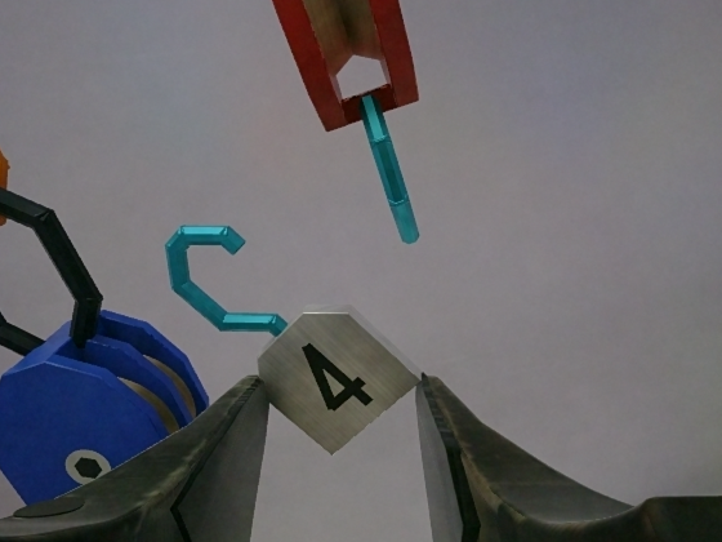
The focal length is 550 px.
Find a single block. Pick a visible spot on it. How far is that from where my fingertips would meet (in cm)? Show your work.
Where the fingertips would meet: at (340, 365), depth ≈ 14.4 cm
Single block: at (353, 29), depth ≈ 10.5 cm
Forward = object depth - fingertip depth = 10.5 - 14.4 = -3.9 cm
Right of the fingertips ≈ 0.5 cm
Down from the fingertips ≈ -6.9 cm
Total distance = √(forward² + right² + down²) = √((-3.9)² + 0.5² + (-6.9)²) = 7.9 cm
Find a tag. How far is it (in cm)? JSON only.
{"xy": [331, 399], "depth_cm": 14.4}
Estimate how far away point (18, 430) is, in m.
0.132
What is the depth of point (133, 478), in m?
0.085
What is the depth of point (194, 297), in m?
0.137
